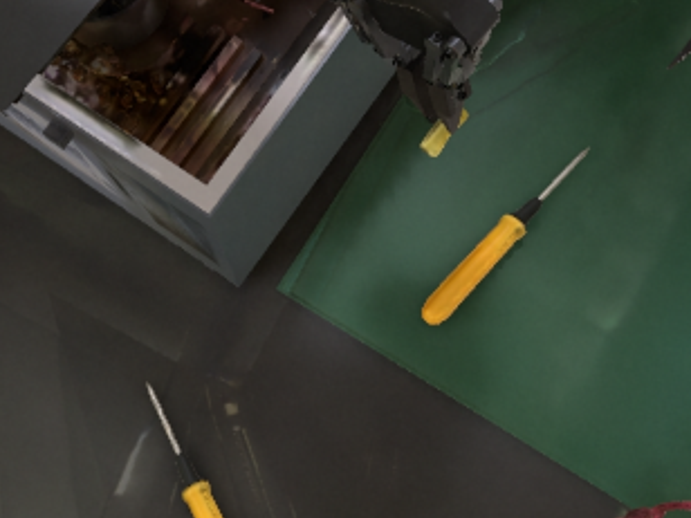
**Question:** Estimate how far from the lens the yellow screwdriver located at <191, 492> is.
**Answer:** about 71.9 cm

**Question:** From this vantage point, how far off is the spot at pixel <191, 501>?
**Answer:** about 72.0 cm

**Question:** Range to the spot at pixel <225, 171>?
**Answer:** about 62.5 cm

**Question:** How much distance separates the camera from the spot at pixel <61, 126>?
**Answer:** about 64.8 cm

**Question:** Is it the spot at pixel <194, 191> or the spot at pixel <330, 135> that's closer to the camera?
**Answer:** the spot at pixel <194, 191>

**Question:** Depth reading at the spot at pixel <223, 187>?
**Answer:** about 62.2 cm

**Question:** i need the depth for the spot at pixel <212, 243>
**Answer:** about 68.0 cm

